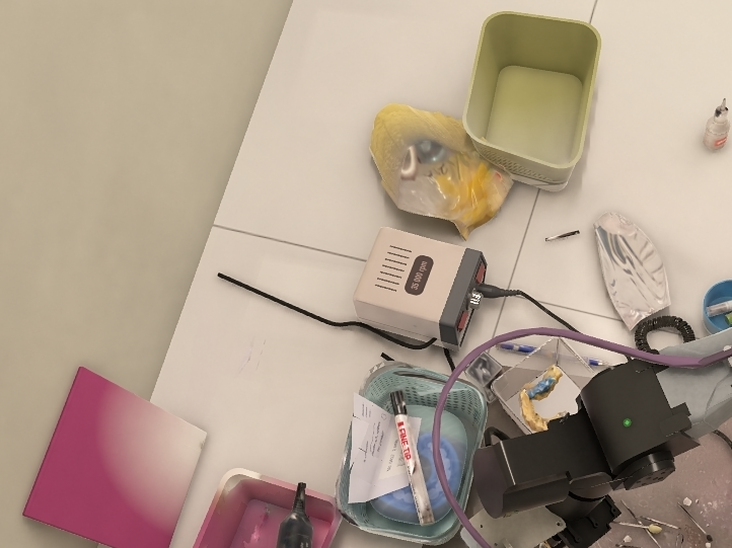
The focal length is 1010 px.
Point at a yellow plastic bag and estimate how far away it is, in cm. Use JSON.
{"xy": [433, 146], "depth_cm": 114.2}
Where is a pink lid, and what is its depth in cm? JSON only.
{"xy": [143, 450], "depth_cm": 104.9}
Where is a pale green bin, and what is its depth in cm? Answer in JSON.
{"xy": [541, 97], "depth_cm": 122.3}
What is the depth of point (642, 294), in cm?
110.6
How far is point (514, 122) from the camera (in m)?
1.216
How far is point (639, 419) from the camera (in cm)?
72.9
